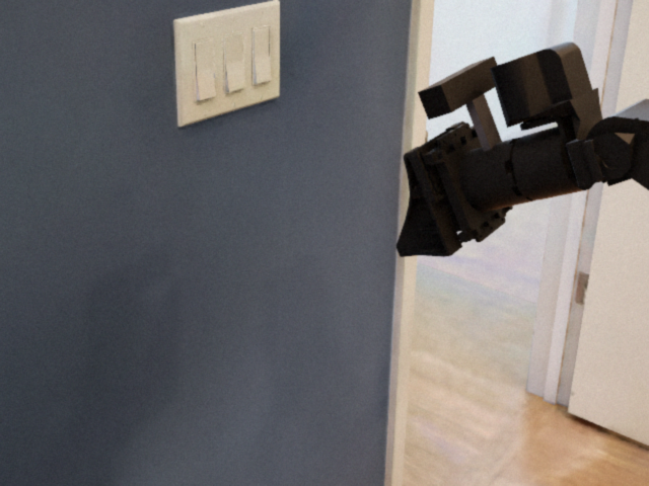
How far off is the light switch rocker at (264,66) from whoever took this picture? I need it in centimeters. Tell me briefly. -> I'd estimate 106 centimeters.
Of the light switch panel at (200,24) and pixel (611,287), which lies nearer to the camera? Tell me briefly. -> It's the light switch panel at (200,24).
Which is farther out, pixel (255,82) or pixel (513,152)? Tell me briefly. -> Farther: pixel (255,82)
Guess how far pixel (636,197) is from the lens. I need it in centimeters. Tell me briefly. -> Looks like 206 centimeters.
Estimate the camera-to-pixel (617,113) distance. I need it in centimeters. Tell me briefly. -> Depth: 71 centimeters.
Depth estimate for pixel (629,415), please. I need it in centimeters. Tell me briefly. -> Maybe 226 centimeters.
